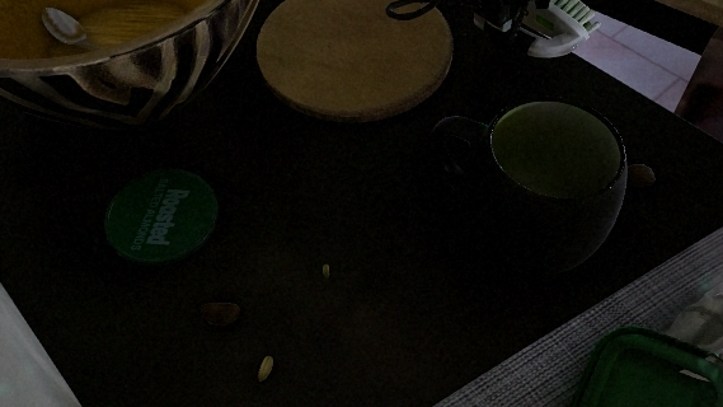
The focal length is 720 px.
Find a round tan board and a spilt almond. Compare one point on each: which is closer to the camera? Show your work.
Round tan board: pixel (383, 66), depth ≈ 64.9 cm
Spilt almond: pixel (215, 309), depth ≈ 51.0 cm
Comparison: 51.0 < 64.9
Answer: spilt almond
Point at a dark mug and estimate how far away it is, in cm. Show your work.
Position in the image: (521, 199)
Edges: (515, 101), (556, 273)
Apparent span = √((556 - 515)² + (273 - 101)²) = 177 px
Physical span ≈ 11.8 cm
Depth = focal length × physical span / apparent span = 720 × 11.8 / 177 = 48.0 cm
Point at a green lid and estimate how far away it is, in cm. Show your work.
Position in the image: (167, 215)
Edges: (109, 243), (213, 191)
Apparent span = √((213 - 109)² + (243 - 191)²) = 116 px
Physical span ≈ 8.8 cm
Depth = focal length × physical span / apparent span = 720 × 8.8 / 116 = 54.6 cm
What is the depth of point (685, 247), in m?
0.536
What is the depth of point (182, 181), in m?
0.586
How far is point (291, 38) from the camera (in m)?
0.677
